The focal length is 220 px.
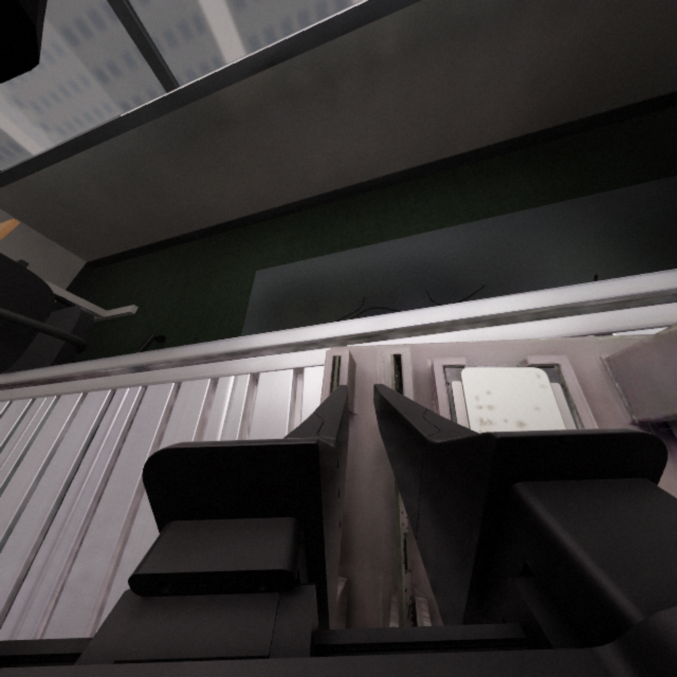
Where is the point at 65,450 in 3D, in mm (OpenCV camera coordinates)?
(-248, 101, 197)

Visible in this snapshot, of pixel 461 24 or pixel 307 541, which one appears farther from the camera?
pixel 461 24

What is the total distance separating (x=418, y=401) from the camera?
13.4cm

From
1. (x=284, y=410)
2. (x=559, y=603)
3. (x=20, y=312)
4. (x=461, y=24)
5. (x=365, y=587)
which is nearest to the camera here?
(x=559, y=603)

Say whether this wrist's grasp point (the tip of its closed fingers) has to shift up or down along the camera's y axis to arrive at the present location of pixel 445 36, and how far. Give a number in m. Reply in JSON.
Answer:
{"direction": "up", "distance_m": 1.557}

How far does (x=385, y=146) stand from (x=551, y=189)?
1046 millimetres

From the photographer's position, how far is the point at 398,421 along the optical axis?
7.3cm

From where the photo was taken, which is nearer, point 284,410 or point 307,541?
point 307,541

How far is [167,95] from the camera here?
3.921ft

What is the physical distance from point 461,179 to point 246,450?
205.2 cm

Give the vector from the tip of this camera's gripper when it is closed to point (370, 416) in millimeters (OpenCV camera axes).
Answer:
(9, 21, 28)

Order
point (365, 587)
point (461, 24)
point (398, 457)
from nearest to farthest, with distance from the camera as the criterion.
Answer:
point (398, 457) → point (365, 587) → point (461, 24)

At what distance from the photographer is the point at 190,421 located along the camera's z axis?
17.7 cm

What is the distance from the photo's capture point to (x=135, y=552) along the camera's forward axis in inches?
5.56

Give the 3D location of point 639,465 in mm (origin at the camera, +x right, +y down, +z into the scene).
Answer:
(49, 21, 36)

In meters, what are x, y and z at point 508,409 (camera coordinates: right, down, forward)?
(0.084, 0.035, 0.107)

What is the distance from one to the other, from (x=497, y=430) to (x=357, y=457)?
74mm

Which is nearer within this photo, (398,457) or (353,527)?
(398,457)

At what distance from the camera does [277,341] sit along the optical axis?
0.193 metres

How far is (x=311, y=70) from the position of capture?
1188mm

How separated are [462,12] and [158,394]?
77.63 inches

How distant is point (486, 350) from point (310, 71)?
6.000 feet

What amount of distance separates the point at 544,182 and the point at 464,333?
1.875 meters

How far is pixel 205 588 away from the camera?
3.2 cm

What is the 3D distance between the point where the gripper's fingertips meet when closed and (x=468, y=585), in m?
0.071

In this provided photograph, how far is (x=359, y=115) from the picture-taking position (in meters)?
1.348

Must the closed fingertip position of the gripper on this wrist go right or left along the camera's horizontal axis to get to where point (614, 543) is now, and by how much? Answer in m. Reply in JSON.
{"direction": "right", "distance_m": 0.024}
